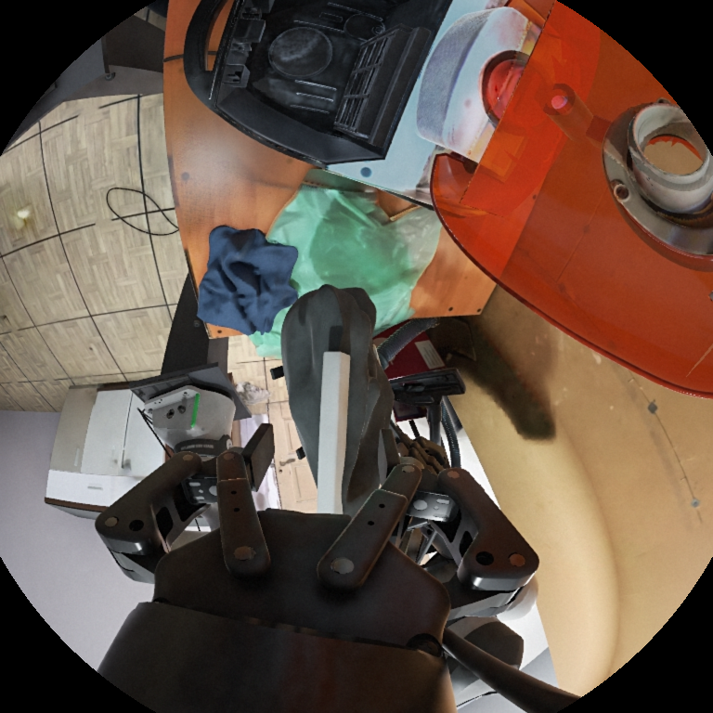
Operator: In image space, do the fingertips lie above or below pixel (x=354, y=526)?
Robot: The fingertips appear above pixel (x=354, y=526) in the photo.
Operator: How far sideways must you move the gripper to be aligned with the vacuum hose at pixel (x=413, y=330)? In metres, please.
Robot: Roughly 0.132 m right.
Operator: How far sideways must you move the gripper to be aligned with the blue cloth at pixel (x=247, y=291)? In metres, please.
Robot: Roughly 0.129 m left.
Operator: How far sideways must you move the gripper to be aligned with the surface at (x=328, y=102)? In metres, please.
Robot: Roughly 0.013 m left.
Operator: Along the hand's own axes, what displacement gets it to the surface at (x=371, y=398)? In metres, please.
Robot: Move the gripper 0.028 m right, 0.012 m up and 0.034 m forward.
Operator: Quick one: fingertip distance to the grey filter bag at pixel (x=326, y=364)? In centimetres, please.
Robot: Distance is 4.3 cm.
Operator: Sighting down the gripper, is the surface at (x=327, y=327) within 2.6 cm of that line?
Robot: no
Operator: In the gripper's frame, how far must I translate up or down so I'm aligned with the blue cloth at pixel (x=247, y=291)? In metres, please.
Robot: You'd move 0.092 m up.
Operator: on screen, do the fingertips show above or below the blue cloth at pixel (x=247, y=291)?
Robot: The fingertips appear below the blue cloth at pixel (x=247, y=291) in the photo.
